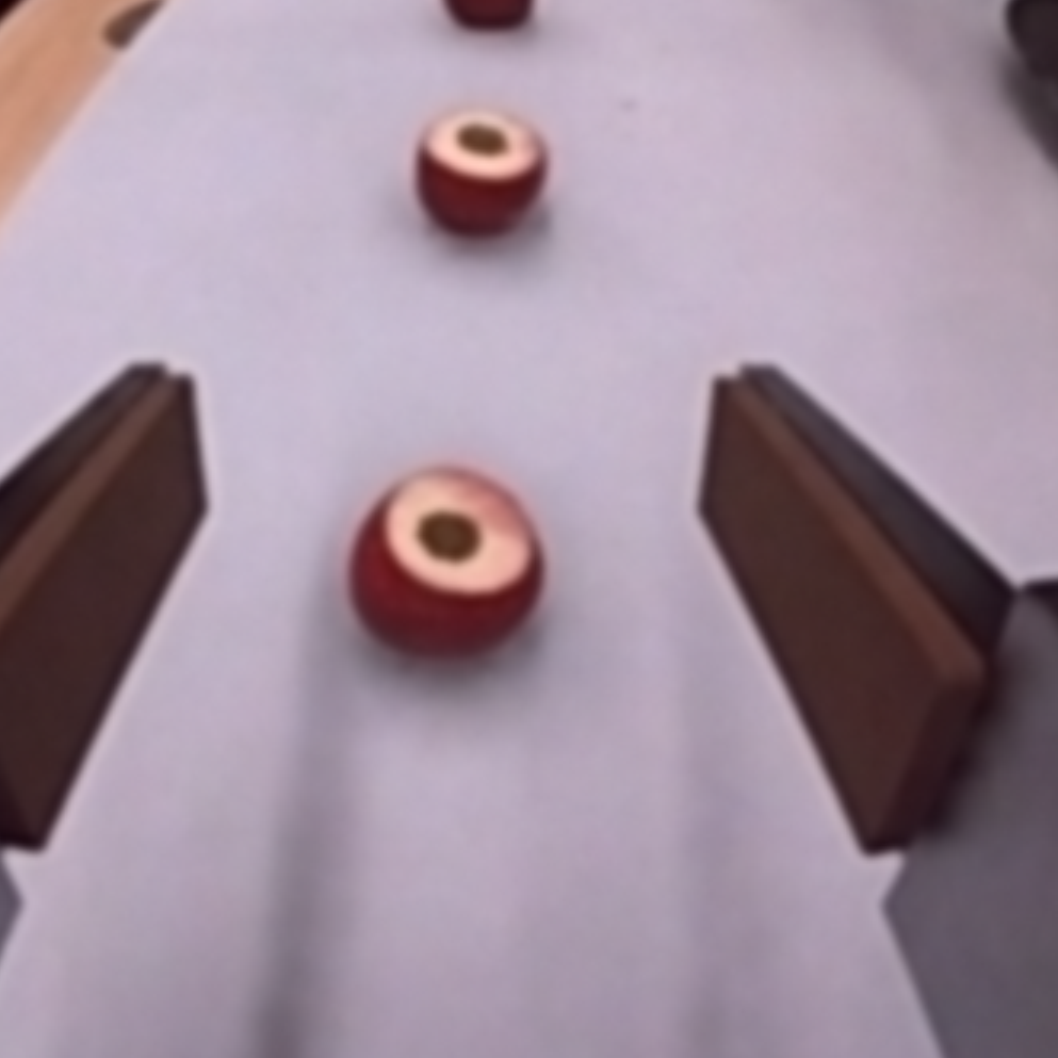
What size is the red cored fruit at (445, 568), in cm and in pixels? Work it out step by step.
Real span ≈ 3.0 cm
Edges: (445, 466), (445, 661)
Span in pixels = 661 − 466 = 195 px
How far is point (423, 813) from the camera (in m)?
0.12
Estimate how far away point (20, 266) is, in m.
0.19
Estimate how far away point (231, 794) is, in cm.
11.8
